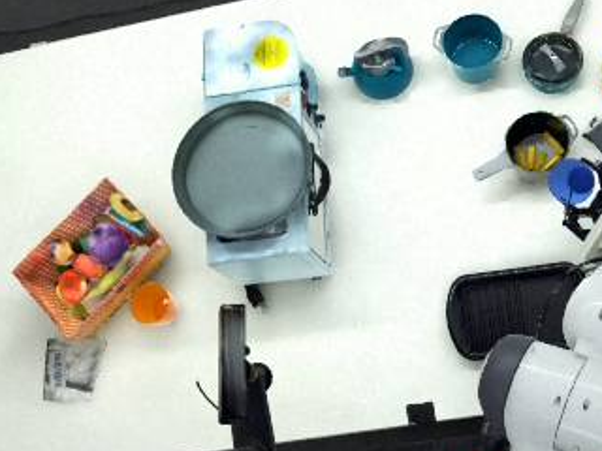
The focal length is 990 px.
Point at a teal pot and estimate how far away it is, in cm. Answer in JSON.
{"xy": [476, 59], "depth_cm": 192.5}
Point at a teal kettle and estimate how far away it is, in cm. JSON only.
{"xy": [392, 79], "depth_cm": 188.9}
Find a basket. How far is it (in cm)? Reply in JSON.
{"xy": [44, 282], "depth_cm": 194.3}
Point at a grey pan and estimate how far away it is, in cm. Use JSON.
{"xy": [271, 155], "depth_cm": 172.6}
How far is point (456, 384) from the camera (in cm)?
174.3
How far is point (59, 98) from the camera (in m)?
2.102
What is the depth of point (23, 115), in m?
2.108
